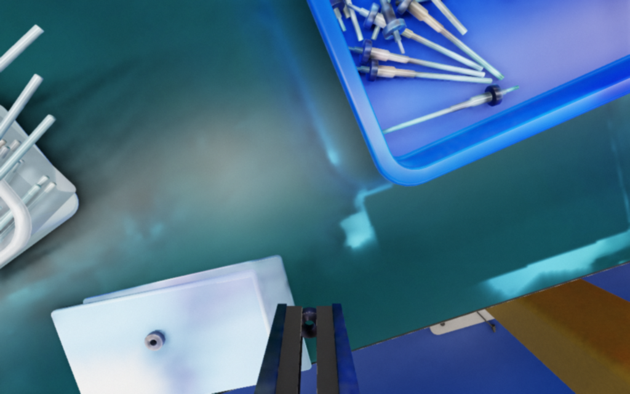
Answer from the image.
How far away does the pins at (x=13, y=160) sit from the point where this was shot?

15.1 centimeters

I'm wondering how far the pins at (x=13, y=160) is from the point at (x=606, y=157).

38.3 centimeters

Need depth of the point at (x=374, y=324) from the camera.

24.0 centimeters

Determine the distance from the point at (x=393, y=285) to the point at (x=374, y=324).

3.7 centimeters

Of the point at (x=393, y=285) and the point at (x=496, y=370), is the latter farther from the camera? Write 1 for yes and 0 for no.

1

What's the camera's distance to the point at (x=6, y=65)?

14.4 centimeters

